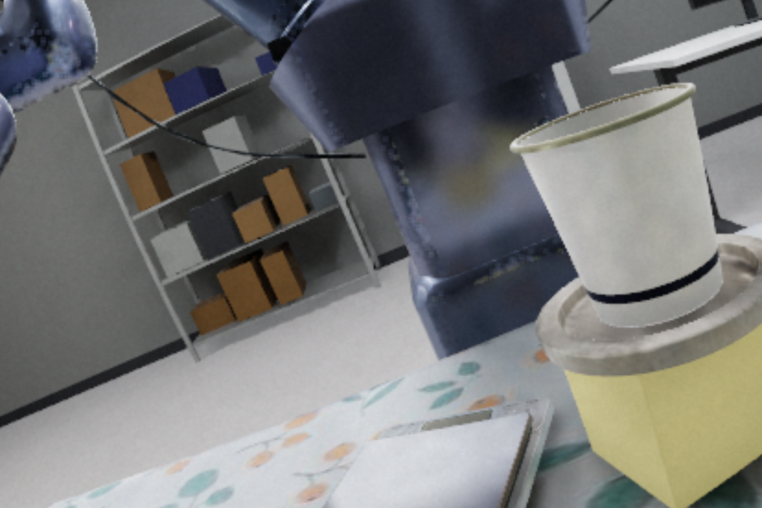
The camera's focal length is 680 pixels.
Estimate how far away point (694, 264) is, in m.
0.23
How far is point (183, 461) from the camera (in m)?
0.48
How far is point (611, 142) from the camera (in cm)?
21.6
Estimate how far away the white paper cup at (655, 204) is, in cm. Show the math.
True size: about 5.7 cm
Edge pixels: (559, 233), (708, 189)
Size in pixels = sqrt((708 - 559)^2 + (233 - 189)^2) = 155 px
Distance from the camera = focal length * true size / size in pixels = 680 * 5.7 / 155 = 25.0 cm
